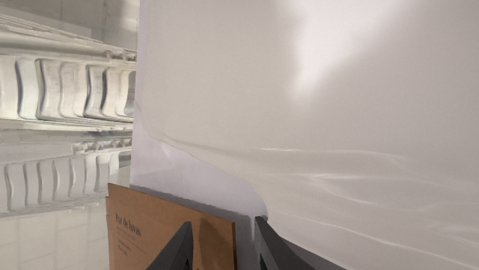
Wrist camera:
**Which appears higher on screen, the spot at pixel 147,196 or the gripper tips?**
the spot at pixel 147,196

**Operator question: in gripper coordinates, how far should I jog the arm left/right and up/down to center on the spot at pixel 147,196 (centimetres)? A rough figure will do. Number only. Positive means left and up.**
(5, -2)

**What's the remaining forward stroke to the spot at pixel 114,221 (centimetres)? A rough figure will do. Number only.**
9

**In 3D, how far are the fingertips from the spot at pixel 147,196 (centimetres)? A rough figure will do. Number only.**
8

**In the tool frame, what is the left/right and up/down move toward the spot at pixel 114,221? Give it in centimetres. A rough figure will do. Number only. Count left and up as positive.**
(10, -7)

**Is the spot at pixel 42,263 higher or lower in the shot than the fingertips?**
lower

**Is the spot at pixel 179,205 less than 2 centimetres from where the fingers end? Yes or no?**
no

